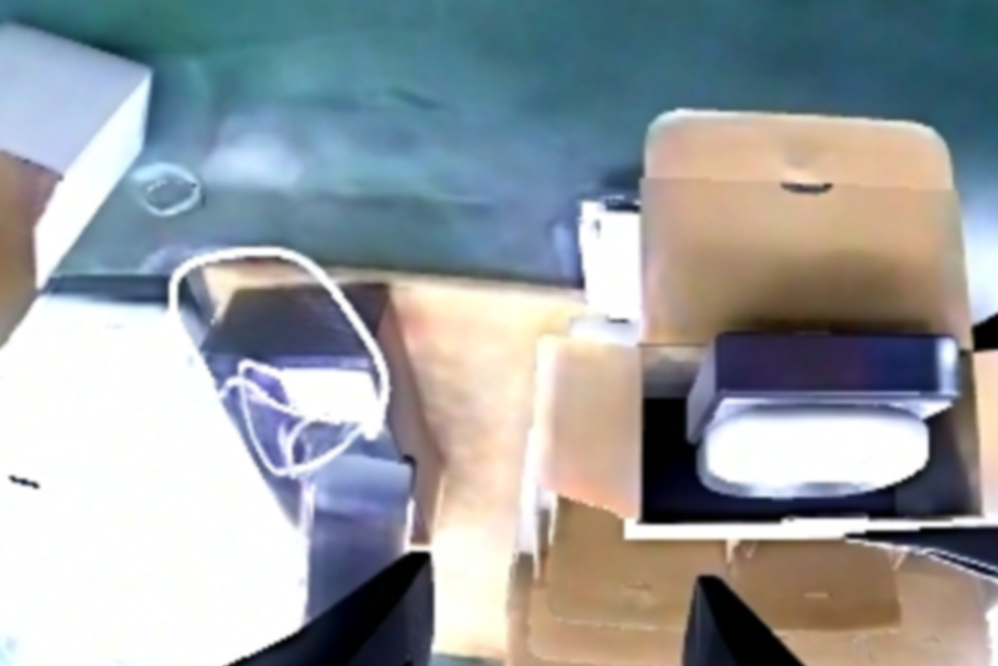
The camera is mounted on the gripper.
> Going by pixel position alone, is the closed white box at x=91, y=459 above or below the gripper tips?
Above
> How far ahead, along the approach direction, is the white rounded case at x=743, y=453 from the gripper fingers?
10.7 cm
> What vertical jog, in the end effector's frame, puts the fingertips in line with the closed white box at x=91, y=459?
Down by 16.5 cm
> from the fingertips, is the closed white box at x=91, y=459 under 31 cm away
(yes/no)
No
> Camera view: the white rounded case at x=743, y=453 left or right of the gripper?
Right
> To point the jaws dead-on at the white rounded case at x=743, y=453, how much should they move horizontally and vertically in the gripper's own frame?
Right by 4.2 cm; down by 4.1 cm
